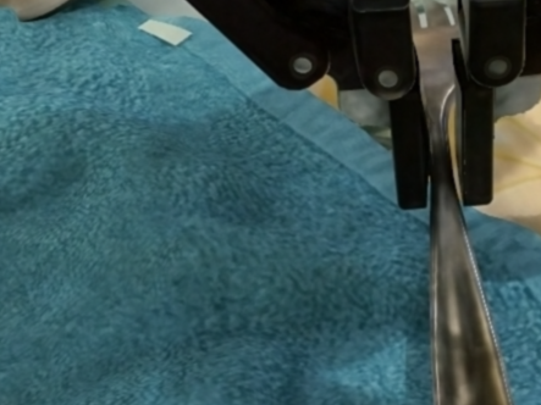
Is the camera more than 80 centimetres away from the spot at x=3, y=345? (yes/no)
No

Range to the spot at x=136, y=217? Round it.
Roughly 38 centimetres

Please determine how far apart the spot at x=377, y=166 and the spot at x=141, y=301 are. Round it.
Roughly 8 centimetres

Guess how far the spot at x=21, y=150 is from the lens. Round it.
Roughly 41 centimetres

